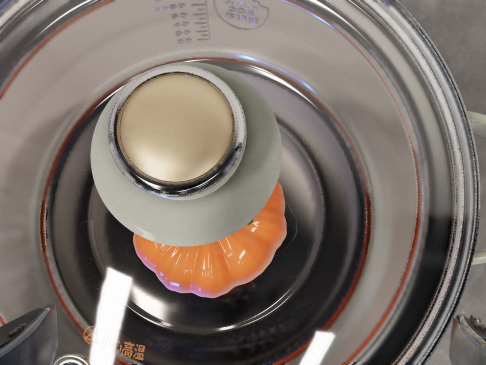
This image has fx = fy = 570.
Where does the spot at x=215, y=125 sit, left or right, with respect to the gripper? left
Where does the spot at x=439, y=18 sit, left or right, with respect to the gripper? right
How far should the fingers shift up or down, in the wrist frame, to be in line with the spot at x=439, y=18 in cm? 6.2cm up
Does the ray from the fingers go within 1cm of the spot at x=225, y=132? no
how far up or down should you move the gripper, in its own frame, to line up on the spot at x=215, y=125 in cm? 3.4cm up
If we only count the gripper's forward direction, how far is the spot at x=215, y=125 from the fingertips in cm? 6.5cm
